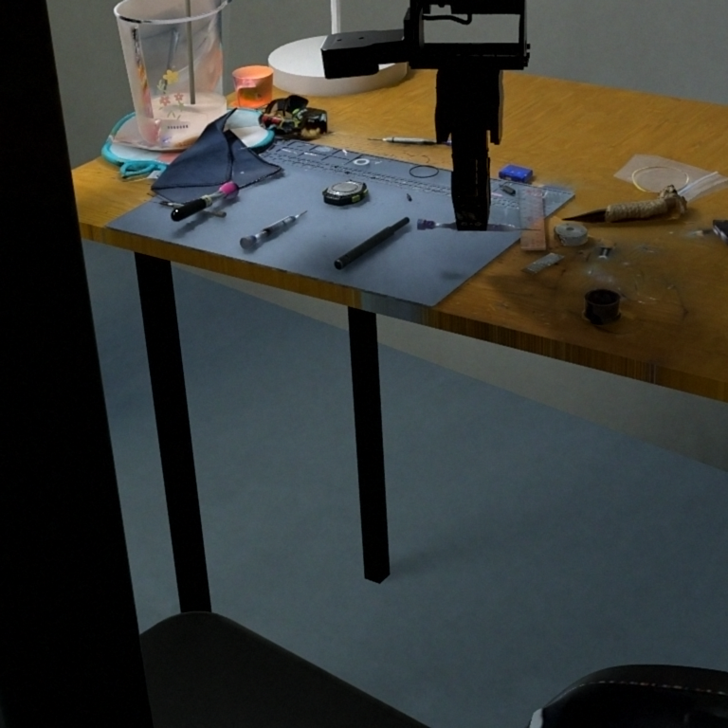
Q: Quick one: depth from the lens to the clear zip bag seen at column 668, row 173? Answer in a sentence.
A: Looking through the camera, the clear zip bag seen at column 668, row 173 is about 5.4ft away.
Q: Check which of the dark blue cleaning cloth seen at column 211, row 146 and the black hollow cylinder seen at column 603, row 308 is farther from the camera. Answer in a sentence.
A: Between the dark blue cleaning cloth seen at column 211, row 146 and the black hollow cylinder seen at column 603, row 308, the object deeper in the scene is the dark blue cleaning cloth.
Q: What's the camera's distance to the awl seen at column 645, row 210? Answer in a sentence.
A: Relative to the camera, the awl seen at column 645, row 210 sits at a depth of 5.1ft.
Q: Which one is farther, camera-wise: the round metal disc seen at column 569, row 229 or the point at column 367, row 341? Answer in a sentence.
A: Depth comparison of the round metal disc seen at column 569, row 229 and the point at column 367, row 341: the farther is the point at column 367, row 341.
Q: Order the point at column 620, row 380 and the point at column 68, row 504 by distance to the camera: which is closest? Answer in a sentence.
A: Between the point at column 620, row 380 and the point at column 68, row 504, the one closer to the camera is the point at column 68, row 504.
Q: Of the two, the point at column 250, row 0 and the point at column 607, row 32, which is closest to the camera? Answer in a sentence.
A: The point at column 250, row 0 and the point at column 607, row 32 differ in depth, and the closer of them is the point at column 607, row 32.
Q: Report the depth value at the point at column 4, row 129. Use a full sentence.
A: The distance between the camera and the point at column 4, row 129 comes out to 3.8ft.
